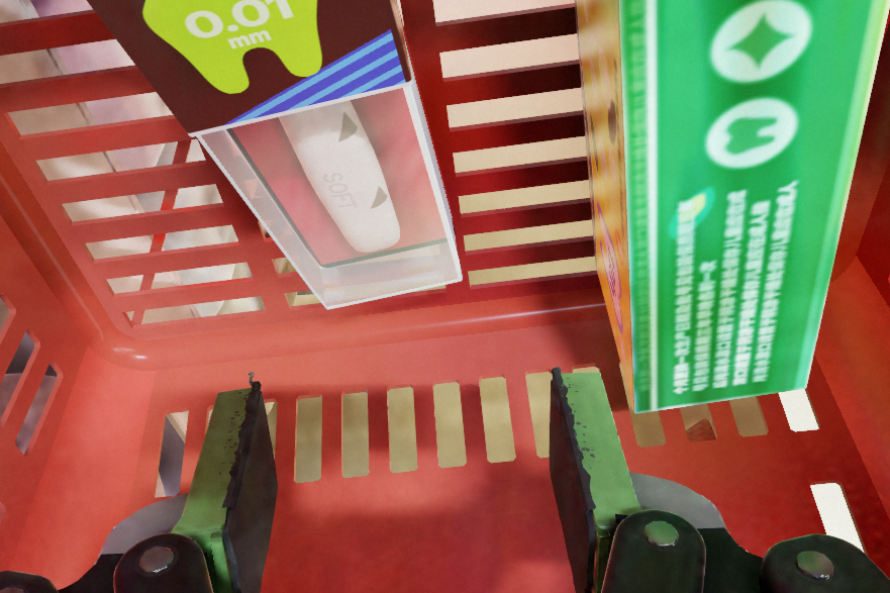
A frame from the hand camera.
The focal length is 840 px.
> Shift needed to aim at the green box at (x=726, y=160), excluding any forward motion?
A. 5.8 centimeters left, 4.4 centimeters down
B. 5.8 centimeters right, 4.4 centimeters up
C. 5.8 centimeters right, 4.4 centimeters down
D. 5.8 centimeters left, 4.4 centimeters up
B. 5.8 centimeters right, 4.4 centimeters up
> In end-effector terms, how much left/right and up/down until the tool tip points at the point at (x=72, y=71)?
A. 13.2 centimeters left, 1.4 centimeters up
B. 13.2 centimeters right, 1.4 centimeters up
A. 13.2 centimeters left, 1.4 centimeters up
> the point at (x=517, y=208) less than 4.3 centimeters from the end effector fingertips
A. No
B. Yes
A. No
